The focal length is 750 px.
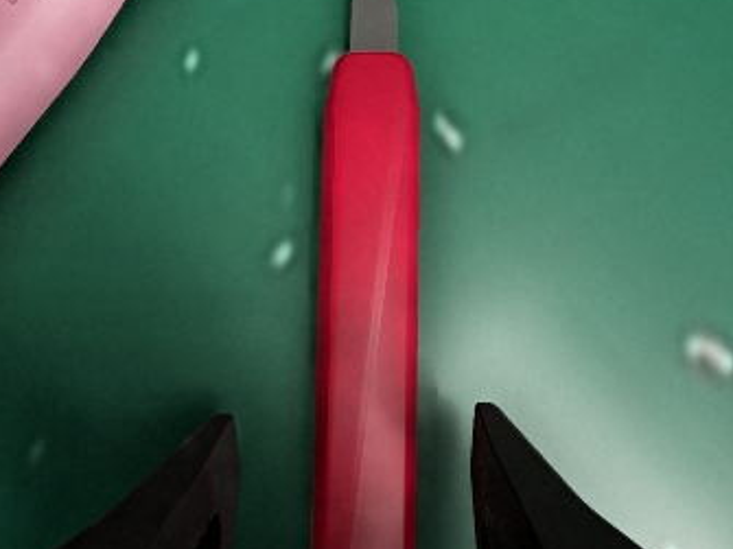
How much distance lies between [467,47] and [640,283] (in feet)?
0.183

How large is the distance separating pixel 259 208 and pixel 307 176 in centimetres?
1.1

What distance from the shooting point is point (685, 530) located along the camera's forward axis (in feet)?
0.413

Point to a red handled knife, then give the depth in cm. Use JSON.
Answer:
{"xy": [346, 456], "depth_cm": 12.2}

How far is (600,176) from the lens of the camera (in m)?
0.138

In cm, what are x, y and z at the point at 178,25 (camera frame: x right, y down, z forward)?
(-3.7, -4.9, 14.6)

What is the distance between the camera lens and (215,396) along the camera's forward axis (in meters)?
0.132

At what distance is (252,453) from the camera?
0.130 metres

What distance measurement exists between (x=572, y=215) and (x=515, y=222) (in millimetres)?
11

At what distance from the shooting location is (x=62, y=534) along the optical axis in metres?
0.129

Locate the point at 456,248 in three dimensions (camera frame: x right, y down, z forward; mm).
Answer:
(17, -5, 136)

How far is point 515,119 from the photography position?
0.461 feet

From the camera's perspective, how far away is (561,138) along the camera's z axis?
140mm

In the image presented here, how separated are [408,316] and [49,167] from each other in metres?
0.074

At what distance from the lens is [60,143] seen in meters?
0.142
